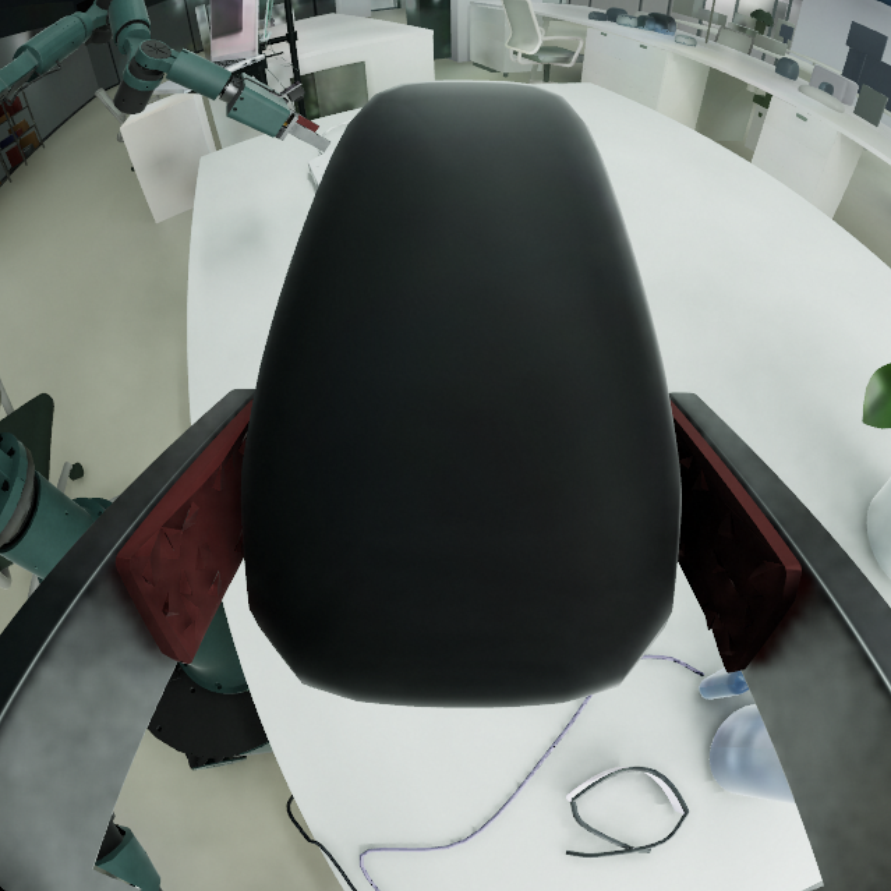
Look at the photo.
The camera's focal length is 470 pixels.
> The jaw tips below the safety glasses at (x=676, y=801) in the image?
No.
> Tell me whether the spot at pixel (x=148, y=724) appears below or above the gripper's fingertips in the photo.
Below.
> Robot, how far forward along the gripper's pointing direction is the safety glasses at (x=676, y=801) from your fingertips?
Approx. 1.8 centimetres.
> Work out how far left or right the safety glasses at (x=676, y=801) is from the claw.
13.7 centimetres to the right.
